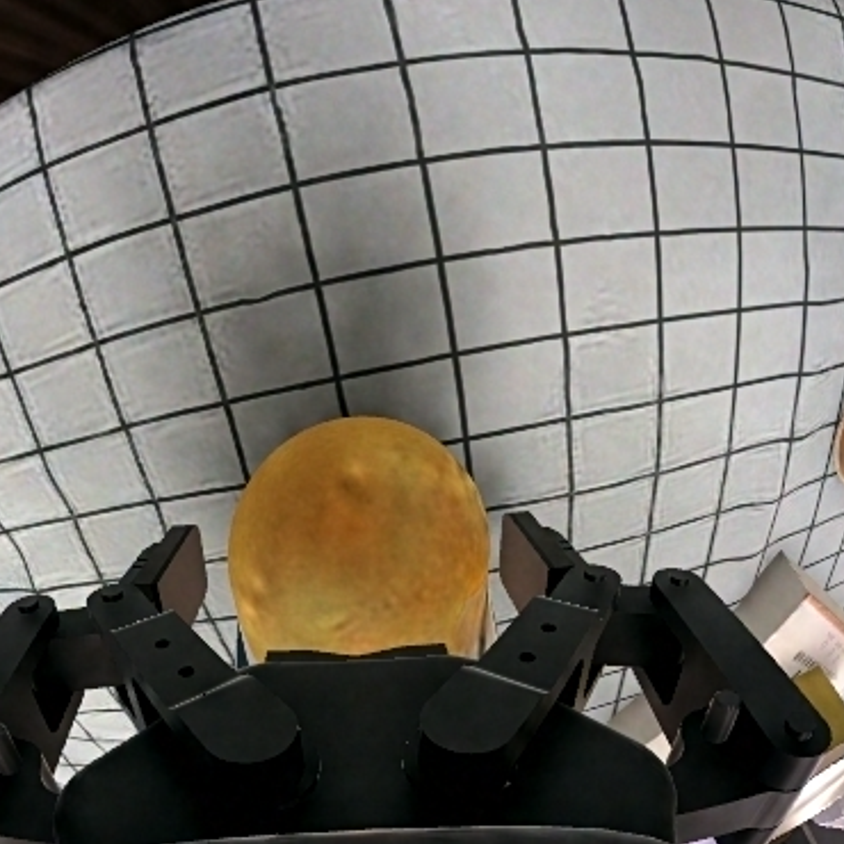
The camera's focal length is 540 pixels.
Q1. How far does the camera sit from pixel (x=603, y=83) in m? No need to be exact.
A1. The camera's distance to pixel (x=603, y=83) comes out to 0.16 m.

Q2. Pixel (x=110, y=226): how do the jaws need to move on all three axes to get there in m? No need to be exact.
A2. Measured from the fingertips in the gripper frame, pixel (x=110, y=226) lies 0.09 m to the left, 0.10 m up and 0.06 m forward.

Q3. Please report the distance between the fingertips and pixel (x=692, y=493). Measure in m. No need to be exact.
A3. From the end effector fingertips to pixel (x=692, y=493) it is 0.20 m.

